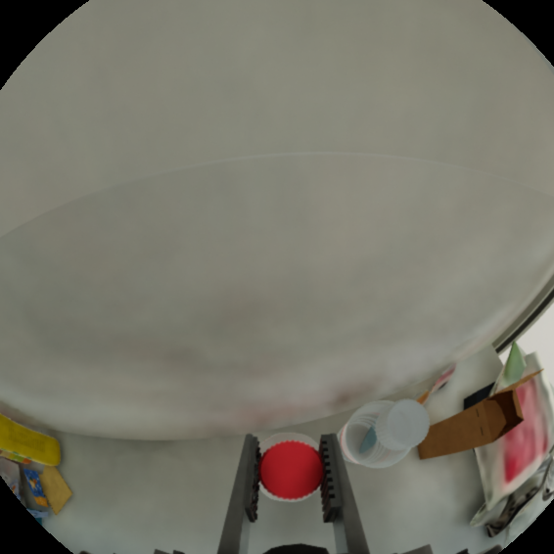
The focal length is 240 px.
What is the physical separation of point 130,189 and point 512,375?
20.13 inches

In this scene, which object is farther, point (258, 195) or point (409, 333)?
point (409, 333)

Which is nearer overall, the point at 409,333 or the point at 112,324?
the point at 112,324

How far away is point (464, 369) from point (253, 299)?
457 mm

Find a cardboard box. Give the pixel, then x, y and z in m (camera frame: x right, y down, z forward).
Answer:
(438, 437), at (0.204, 0.203, 0.202)

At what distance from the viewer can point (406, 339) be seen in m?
0.144

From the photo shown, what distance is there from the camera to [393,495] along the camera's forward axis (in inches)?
7.74

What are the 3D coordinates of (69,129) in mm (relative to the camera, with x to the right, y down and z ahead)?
(-45, -32, 31)

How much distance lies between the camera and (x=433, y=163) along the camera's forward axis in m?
0.055

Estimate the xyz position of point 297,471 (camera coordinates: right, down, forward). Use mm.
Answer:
(8, 85, 79)

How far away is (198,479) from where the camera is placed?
0.230m

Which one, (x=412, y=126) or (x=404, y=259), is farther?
(x=404, y=259)

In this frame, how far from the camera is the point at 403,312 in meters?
0.114

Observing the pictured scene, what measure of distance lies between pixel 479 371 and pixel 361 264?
0.461 metres

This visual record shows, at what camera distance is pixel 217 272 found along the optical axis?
6.9cm

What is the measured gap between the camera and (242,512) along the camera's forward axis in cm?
5.4

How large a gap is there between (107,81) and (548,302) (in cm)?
53.0

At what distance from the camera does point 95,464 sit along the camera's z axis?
0.215m
